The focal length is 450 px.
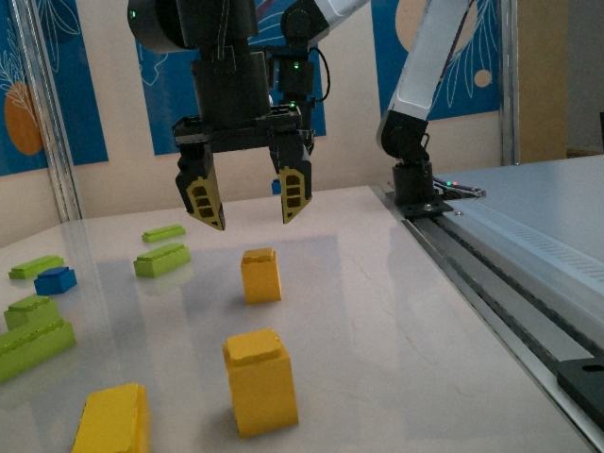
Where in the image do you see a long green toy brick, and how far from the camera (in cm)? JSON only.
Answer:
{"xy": [7, 364], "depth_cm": 31.4}

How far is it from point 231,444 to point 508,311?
0.223m

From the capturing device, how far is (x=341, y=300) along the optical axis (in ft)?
1.278

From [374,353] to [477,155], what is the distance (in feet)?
2.818

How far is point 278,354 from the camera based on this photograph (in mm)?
228

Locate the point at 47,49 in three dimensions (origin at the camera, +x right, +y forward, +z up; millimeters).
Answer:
(-591, 1012, 411)

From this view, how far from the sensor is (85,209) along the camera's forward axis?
109.7 centimetres

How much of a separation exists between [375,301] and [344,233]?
240 millimetres

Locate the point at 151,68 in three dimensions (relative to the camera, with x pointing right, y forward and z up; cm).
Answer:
(-34.7, 101.6, 36.5)

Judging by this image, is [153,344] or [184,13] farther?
[153,344]

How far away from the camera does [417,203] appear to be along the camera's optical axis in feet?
2.359

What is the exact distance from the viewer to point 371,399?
250 millimetres

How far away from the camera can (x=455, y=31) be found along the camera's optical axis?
668 mm

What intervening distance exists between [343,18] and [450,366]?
577 millimetres

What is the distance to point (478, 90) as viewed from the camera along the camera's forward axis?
1.009 m

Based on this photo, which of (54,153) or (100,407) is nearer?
(100,407)

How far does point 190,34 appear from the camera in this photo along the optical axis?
1.032 feet

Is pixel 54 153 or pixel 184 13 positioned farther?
pixel 54 153

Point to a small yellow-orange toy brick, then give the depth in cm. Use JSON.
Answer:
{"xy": [249, 360], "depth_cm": 22.4}

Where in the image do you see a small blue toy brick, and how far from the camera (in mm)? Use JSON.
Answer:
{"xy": [62, 279], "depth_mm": 499}
